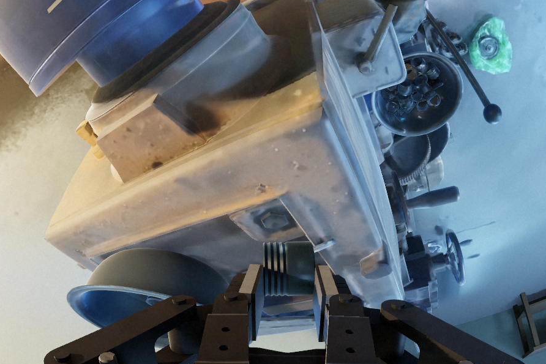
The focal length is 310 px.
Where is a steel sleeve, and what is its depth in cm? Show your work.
Pixel: (282, 258)
Opposite edges: (288, 241), (289, 296)
Span in the image = sqrt((289 - 288)^2 + (296 - 241)^2) = 55 px
Actual span: about 2.8 cm
Distance = focal length * actual span / span in the image = 310 * 2.8 / 55 = 15.8 cm
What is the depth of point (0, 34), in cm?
13.5
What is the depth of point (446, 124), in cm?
115.1
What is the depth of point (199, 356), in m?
0.07
